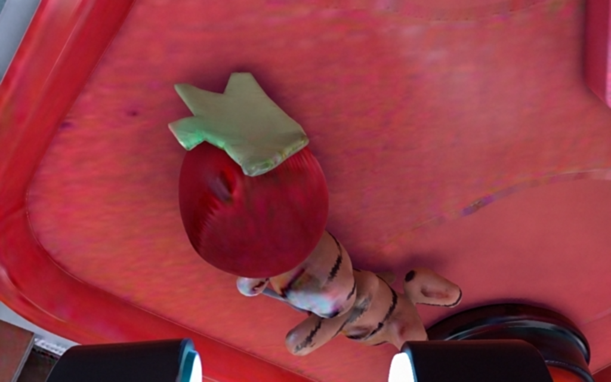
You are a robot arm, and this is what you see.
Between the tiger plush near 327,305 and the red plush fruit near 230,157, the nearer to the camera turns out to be the red plush fruit.
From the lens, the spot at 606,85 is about 150 mm away.
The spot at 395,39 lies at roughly 155 mm from the camera.
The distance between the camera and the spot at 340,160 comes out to 180 mm.
